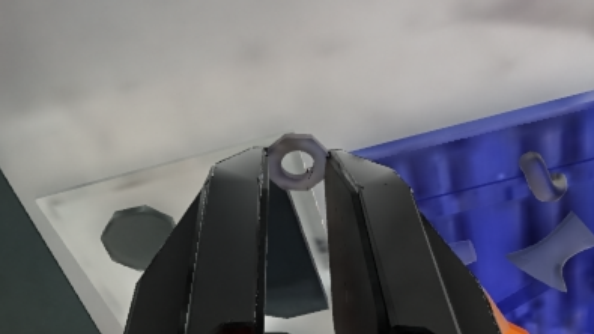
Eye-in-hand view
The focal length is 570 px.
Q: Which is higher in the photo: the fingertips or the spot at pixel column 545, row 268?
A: the fingertips
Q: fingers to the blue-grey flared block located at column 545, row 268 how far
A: roughly 0.086 m
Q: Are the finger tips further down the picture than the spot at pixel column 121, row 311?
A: no
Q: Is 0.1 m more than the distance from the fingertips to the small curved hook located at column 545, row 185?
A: yes
